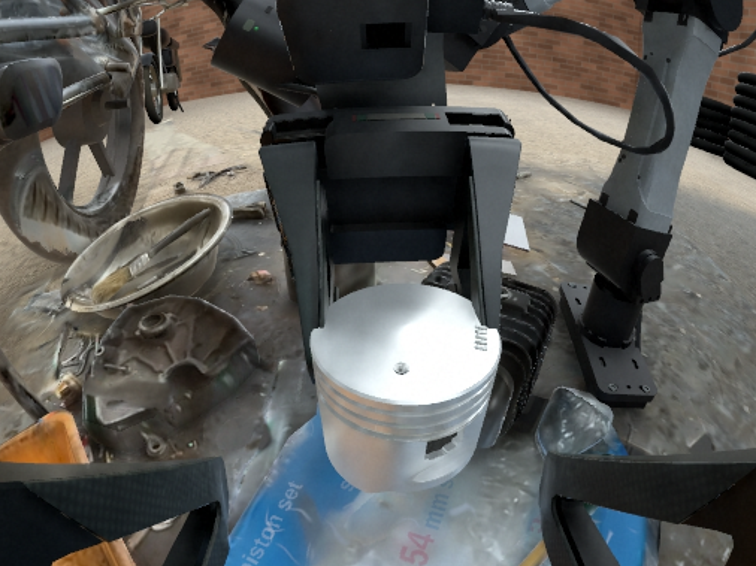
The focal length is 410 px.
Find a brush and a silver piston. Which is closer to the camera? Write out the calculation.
Brush: pixel (117, 278), depth ≈ 51.3 cm
Silver piston: pixel (380, 426), depth ≈ 9.9 cm
Compare the depths: 9.9 < 51.3
Closer to the camera: silver piston
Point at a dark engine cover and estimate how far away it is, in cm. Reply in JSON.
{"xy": [126, 378], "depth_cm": 35.7}
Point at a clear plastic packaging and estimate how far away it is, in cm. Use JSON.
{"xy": [565, 409], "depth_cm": 30.1}
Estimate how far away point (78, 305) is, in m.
0.440
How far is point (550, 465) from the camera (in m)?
0.082
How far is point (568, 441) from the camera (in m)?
0.278
